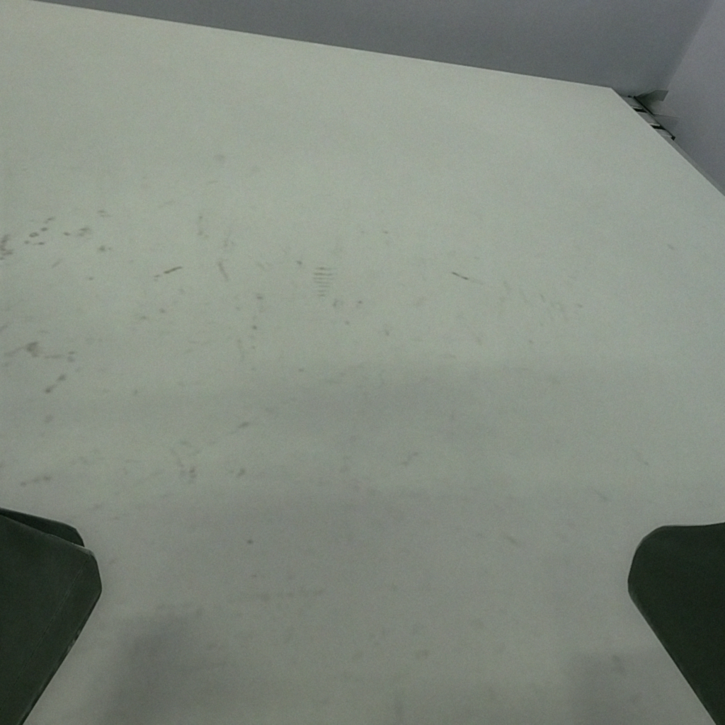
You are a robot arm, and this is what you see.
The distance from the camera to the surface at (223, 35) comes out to 0.35m.
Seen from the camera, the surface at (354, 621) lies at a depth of 0.12m.
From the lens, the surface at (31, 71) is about 0.27m away.
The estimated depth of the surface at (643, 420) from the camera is 0.18m.
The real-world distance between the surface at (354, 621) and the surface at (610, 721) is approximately 0.06m.
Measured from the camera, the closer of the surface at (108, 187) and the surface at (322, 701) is the surface at (322, 701).
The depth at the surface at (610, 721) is 0.12m.
